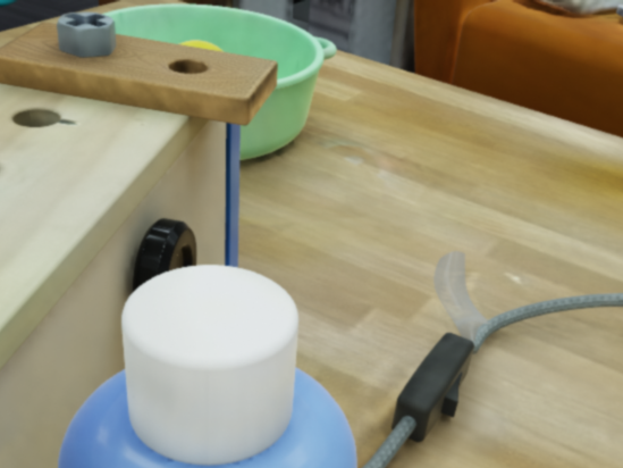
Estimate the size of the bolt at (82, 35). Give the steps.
Real size ≈ 1.9 cm
Opposite edges: (57, 35), (115, 35)
Size in the image = 115 − 57 = 58 px
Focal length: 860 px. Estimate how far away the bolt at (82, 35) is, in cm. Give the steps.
Distance = focal length × real size / size in the image = 860 × 1.9 / 58 = 28.2 cm
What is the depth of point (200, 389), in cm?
12.3
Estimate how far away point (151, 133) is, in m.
0.273
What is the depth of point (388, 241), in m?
0.476
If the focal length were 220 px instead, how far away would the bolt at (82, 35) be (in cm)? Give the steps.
Distance = focal length × real size / size in the image = 220 × 1.9 / 58 = 7.2 cm
